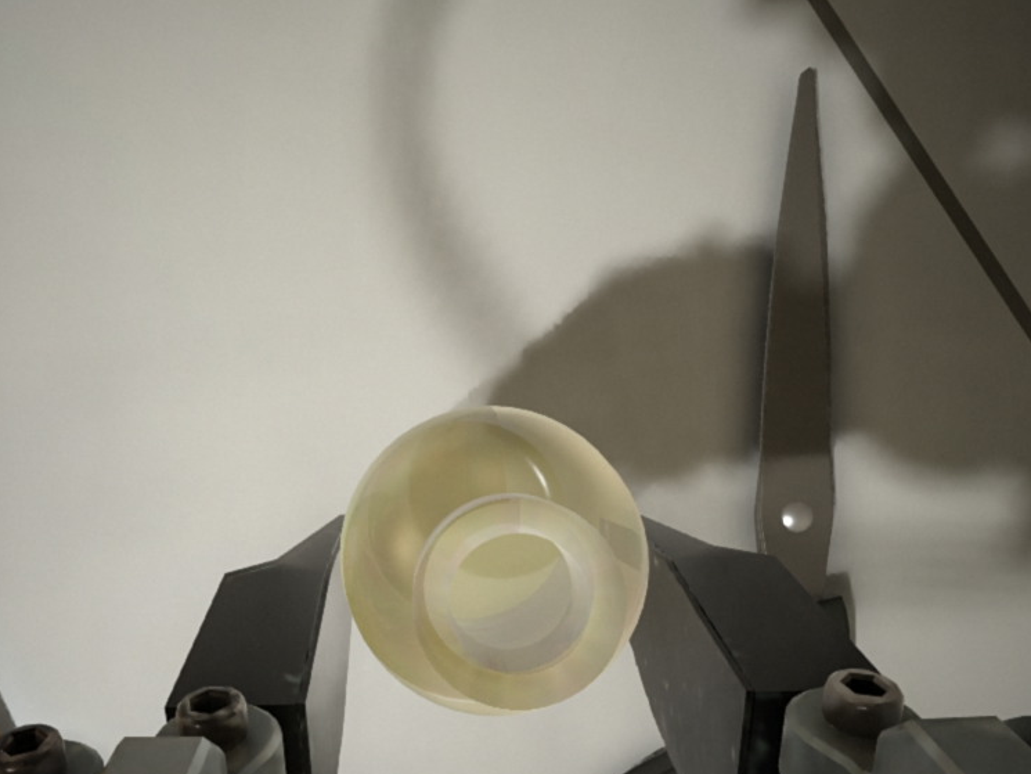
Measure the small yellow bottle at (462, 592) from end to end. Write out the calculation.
Actual size ≈ 3.3 cm
Opposite edges: (386, 669), (601, 454)
Size in the image = √((601 - 386)² + (669 - 454)²) = 304 px
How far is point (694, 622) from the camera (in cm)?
8.8
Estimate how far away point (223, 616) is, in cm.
9.0
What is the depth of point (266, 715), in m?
0.07
